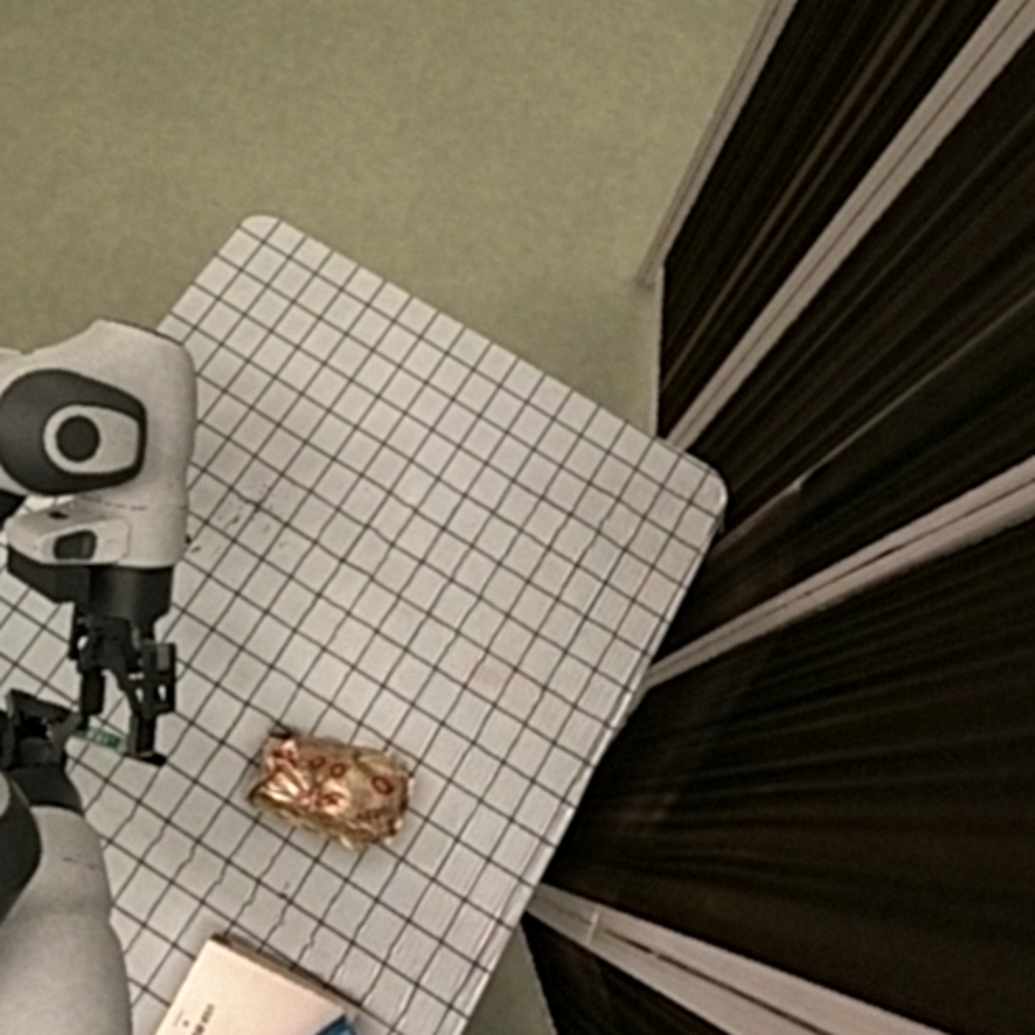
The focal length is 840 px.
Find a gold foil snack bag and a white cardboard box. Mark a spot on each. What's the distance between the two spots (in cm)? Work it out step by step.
Gold foil snack bag: pixel (375, 786), depth ≈ 86.8 cm
White cardboard box: pixel (229, 982), depth ≈ 80.2 cm
Offset across the image ≈ 21.9 cm
Depth offset = 86.8 − 80.2 = 6.6 cm
Distance = √(offset across the image² + depth offset²) = √(21.9² + 6.6²) = 22.9 cm
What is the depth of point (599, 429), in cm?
101.9
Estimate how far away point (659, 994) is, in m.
0.717
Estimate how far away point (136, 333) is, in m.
0.608
